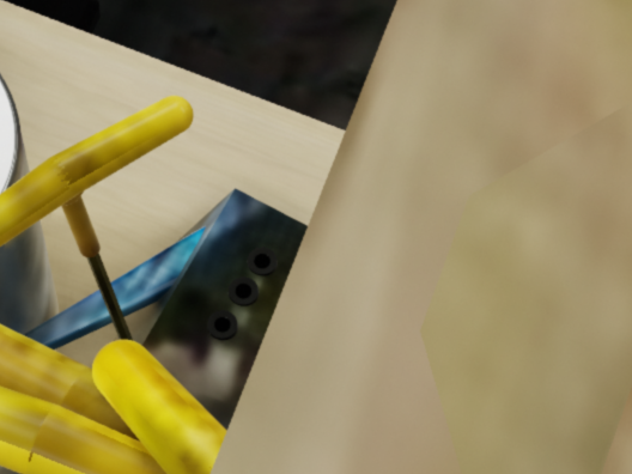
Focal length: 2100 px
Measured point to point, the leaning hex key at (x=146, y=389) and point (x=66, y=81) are 30.6 cm apart.
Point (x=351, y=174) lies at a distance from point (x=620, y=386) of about 7.4 cm.
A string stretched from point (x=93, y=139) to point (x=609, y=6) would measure 16.3 cm.
